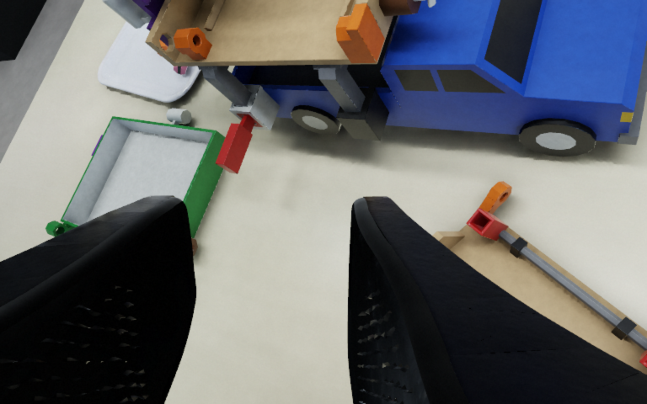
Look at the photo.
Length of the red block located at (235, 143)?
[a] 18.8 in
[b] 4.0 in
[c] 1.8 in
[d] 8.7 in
c
